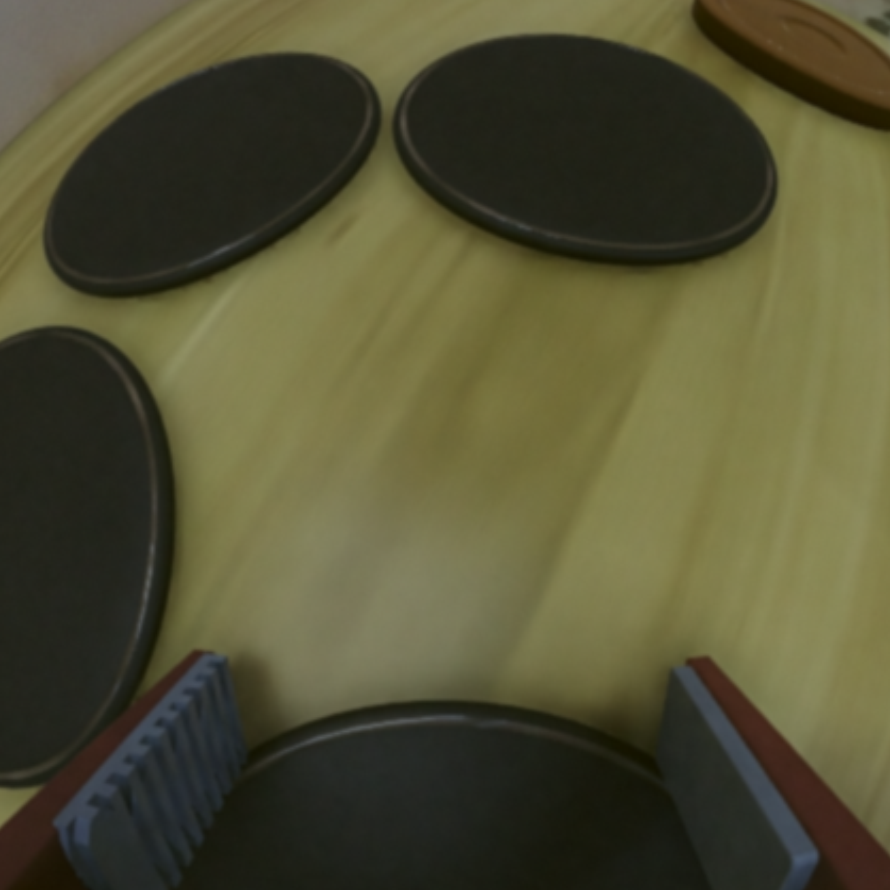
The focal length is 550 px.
### In the wrist camera's image, what's the vertical gap between the brown round lid at pixel column 803, row 50 and the gripper's pointing direction, in mm?
up by 189 millimeters

### From the fingertips, how far forward (along the gripper axis) is the black coaster at pixel column 505, row 158, in mm?
approximately 61 millimeters

### How far off are the gripper fingertips from the spot at column 113, row 190, in mm?
approximately 161 millimeters

### Move the end effector until it points at the black coaster at pixel column 505, row 158 — how far in each direction, sideways and vertical, in mm?
right by 12 millimeters; up by 105 millimeters

### is the brown round lid at pixel column 803, row 50 more right than the gripper fingers
Reply YES or NO.
YES

### how much further forward from the fingertips to the brown round lid at pixel column 803, row 50
[mm]
approximately 100 millimeters

### Before approaching the spot at column 305, row 158, how far must I move horizontally and vertically to be lined up, in mm?
left by 39 millimeters; up by 109 millimeters

